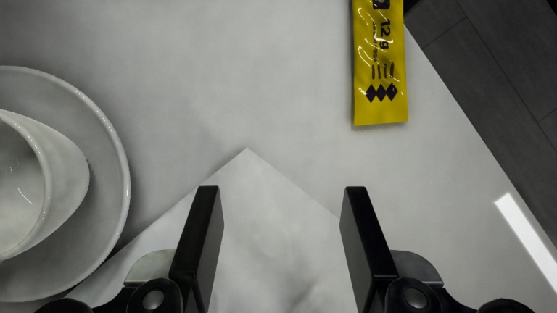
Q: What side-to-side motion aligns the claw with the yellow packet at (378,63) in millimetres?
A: right 55
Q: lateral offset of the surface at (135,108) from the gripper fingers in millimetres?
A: left 83
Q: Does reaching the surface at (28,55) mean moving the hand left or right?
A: left
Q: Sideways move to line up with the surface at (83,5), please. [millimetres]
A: left 110
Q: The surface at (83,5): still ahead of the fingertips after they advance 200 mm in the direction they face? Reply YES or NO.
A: NO.
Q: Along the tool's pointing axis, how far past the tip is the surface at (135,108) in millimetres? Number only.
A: 73
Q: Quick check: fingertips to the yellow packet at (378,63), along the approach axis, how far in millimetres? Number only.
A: 85
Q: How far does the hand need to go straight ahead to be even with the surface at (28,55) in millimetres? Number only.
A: 87
